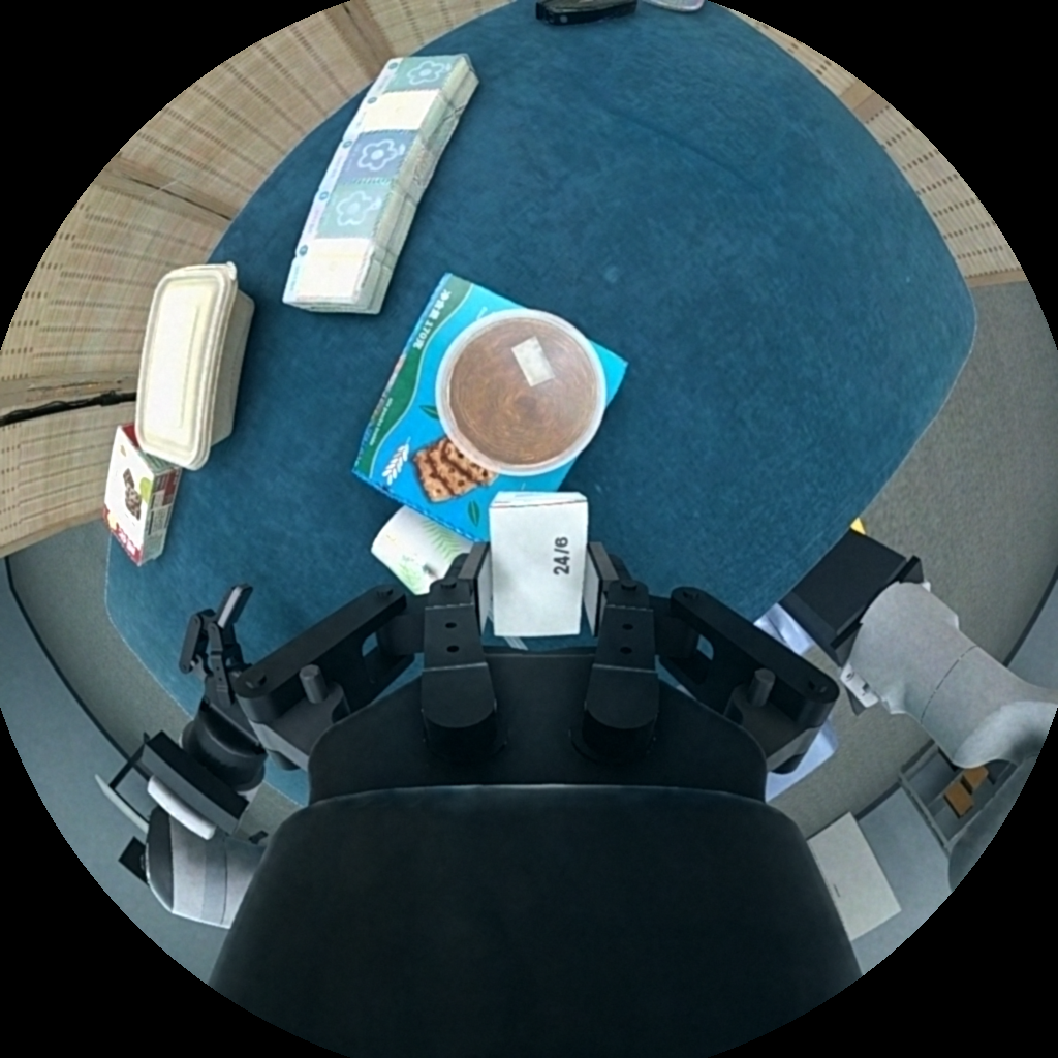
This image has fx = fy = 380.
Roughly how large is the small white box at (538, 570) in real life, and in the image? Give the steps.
Physical size ≈ 6.0 cm
Endpoints: (538, 493), (538, 636)
Apparent size = 636 − 493 = 143 px
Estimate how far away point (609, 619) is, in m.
0.085
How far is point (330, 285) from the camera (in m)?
0.214
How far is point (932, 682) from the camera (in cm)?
21.4
